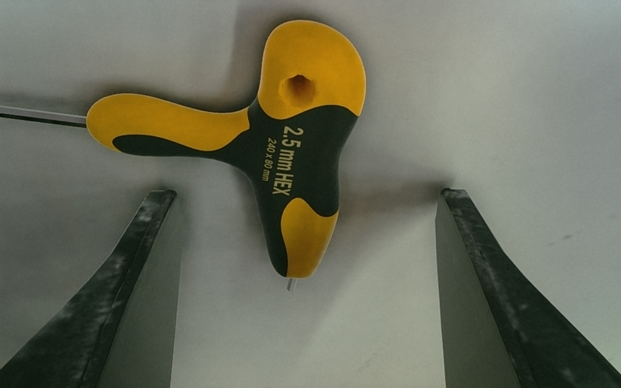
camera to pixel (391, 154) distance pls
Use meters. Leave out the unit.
0.128
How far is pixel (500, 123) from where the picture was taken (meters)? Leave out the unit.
0.122
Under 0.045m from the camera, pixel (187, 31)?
No
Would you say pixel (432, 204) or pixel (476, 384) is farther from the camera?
pixel (432, 204)
